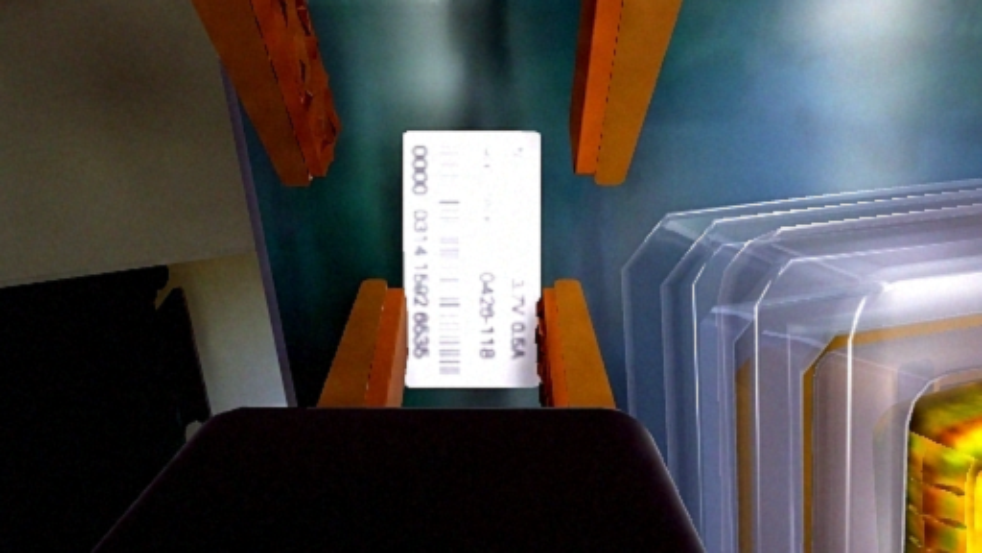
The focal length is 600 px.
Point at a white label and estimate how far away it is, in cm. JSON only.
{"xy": [478, 208], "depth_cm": 10.4}
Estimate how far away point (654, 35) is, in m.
0.069
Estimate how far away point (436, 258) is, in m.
0.105
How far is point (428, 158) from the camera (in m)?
0.104
